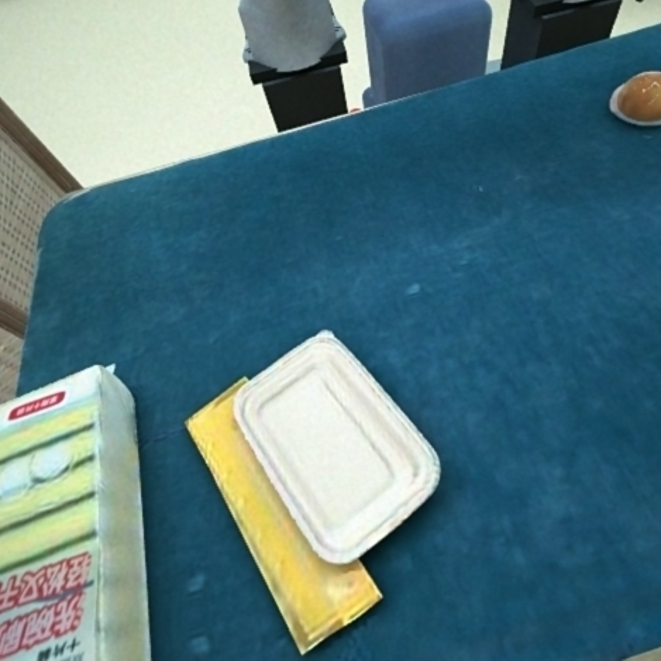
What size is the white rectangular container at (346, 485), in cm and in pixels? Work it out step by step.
Physical size ≈ 18.8 cm
Opposite edges: (267, 367), (395, 527)
Size in pixels = √((395 - 267)² + (527 - 367)²) = 205 px
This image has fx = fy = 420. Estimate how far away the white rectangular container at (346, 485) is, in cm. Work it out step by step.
Distance from the camera = focal length · physical size / size in pixels = 420 · 18.8 / 205 = 38.5 cm
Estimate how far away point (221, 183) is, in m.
0.61
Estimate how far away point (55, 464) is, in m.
0.35
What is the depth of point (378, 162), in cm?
59.2
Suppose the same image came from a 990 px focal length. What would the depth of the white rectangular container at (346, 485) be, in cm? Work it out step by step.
Distance from the camera = focal length · physical size / size in pixels = 990 · 18.8 / 205 = 90.8 cm
